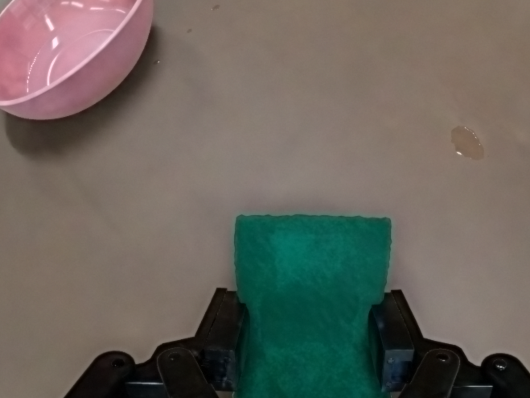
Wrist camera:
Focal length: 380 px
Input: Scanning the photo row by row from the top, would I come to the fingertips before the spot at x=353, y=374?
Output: yes
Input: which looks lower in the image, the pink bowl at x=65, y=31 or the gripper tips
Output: the gripper tips
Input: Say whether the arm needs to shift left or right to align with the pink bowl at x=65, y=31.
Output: left
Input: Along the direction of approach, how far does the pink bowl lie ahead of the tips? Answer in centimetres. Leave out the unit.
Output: 9.4
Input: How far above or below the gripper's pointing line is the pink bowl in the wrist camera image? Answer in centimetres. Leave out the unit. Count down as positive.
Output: -16.2
